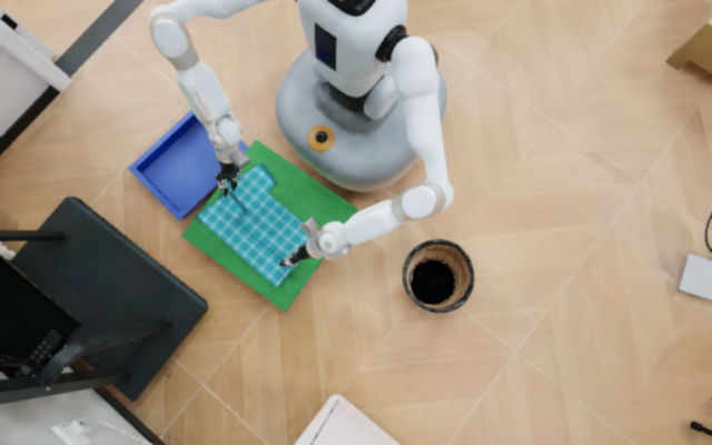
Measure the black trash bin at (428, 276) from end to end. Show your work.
Physical span ≈ 23.5 cm
Edges: (438, 239), (438, 312)
Apparent span = 312 - 239 = 73 px
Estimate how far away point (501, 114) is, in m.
2.121
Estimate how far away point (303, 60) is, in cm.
191.3
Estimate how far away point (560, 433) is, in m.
1.873
